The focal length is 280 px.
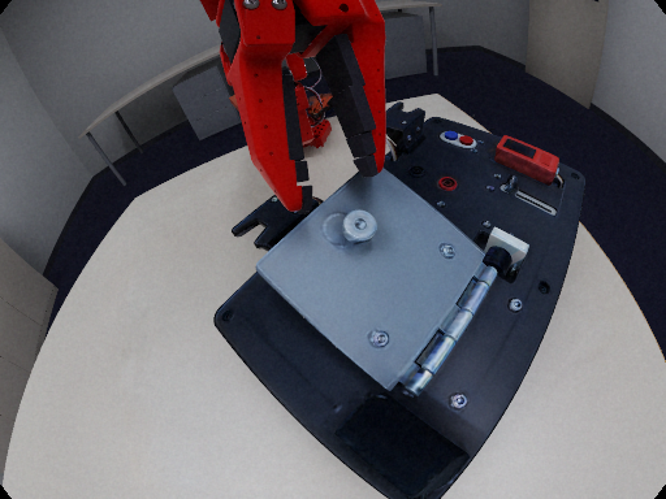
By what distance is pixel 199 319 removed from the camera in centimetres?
25.0

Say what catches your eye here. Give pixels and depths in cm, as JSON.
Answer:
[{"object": "black task board box", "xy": [468, 273], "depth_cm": 12.9}]

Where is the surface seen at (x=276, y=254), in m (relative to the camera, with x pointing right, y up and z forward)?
(-0.025, -0.002, 0.124)

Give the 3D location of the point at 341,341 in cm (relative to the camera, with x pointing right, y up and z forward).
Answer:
(0.4, -3.8, 11.2)

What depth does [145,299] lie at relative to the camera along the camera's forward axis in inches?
11.09

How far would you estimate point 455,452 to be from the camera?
8.0 centimetres

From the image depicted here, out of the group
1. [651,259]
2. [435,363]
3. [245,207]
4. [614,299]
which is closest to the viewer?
[435,363]

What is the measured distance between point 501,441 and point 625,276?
135.2 centimetres

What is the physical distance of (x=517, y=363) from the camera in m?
0.103

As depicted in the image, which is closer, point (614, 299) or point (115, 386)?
point (614, 299)

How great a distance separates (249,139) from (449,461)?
142 mm

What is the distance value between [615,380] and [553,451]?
0.083m

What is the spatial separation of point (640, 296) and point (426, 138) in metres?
1.398

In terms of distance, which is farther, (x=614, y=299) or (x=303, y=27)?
(x=614, y=299)

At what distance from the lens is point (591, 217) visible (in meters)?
0.981

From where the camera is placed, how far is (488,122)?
1578mm

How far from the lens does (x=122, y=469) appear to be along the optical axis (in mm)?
158

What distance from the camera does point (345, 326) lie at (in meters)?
0.115
